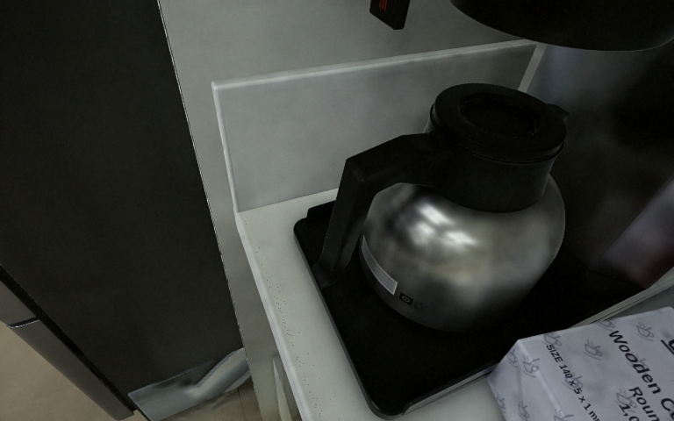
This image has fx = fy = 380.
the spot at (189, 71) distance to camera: 321 mm
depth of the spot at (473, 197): 262 mm
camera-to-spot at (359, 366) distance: 308 mm
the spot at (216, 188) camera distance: 417 mm
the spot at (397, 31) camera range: 376 mm
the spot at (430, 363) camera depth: 312 mm
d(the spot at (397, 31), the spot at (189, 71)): 202 mm
